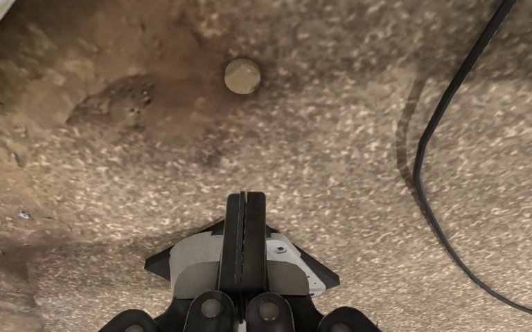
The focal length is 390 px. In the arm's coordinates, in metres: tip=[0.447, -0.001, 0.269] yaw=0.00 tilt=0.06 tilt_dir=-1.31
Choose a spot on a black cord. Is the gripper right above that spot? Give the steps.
Black cord: pixel (470, 57)
Going straight down, the gripper lands: above the picture
Error right in the picture ≈ 0.154 m
Error up in the picture ≈ -0.038 m
Picture right, in the arm's axes = (cos(yaw), sin(yaw)) = (cos(0.00), sin(0.00)) = (1.000, 0.000)
Picture up, in the arm's axes = (-sin(yaw), cos(yaw)) = (0.000, 1.000)
Move = error right * picture right + error up * picture up = 0.154 * (1.000, 0.000) + (-0.038) * (0.000, 1.000) = (0.154, -0.038) m
Target = tip + move = (0.447, -0.001) + (0.154, -0.038) = (0.601, -0.039) m
Length of the move = sqrt(0.154^2 + (-0.038)^2) = 0.159 m
Lined up (within 0.02 m)? 0.159 >= 0.02, so no
